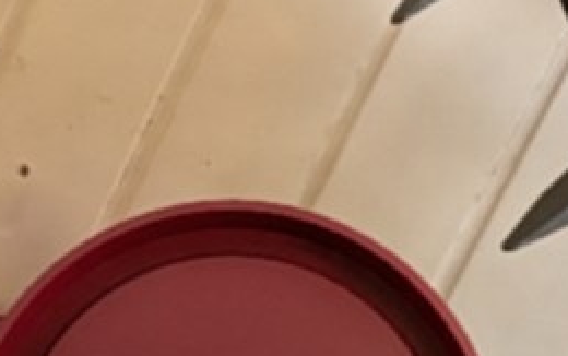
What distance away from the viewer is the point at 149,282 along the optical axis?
0.180 m

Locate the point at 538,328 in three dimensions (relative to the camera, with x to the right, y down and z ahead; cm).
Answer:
(16.2, 9.6, 72.3)

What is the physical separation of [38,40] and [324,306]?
1.795 feet

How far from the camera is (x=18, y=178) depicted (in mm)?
701

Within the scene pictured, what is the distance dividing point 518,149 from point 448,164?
0.045 meters

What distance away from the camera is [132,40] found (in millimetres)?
695

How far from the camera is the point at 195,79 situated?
69.9cm

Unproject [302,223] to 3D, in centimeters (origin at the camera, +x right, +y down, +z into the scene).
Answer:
(0.3, 0.7, 18.1)

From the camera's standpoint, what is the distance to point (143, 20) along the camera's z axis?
69.4 cm

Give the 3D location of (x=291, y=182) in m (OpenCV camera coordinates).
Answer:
(0.005, 0.003, 0.708)

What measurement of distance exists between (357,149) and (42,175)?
0.197 metres

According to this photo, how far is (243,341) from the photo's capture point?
6.97 inches

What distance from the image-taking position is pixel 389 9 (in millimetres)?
700

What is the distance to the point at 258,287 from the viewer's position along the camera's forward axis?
181mm

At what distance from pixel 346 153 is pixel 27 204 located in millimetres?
202

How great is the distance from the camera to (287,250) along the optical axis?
0.186 metres
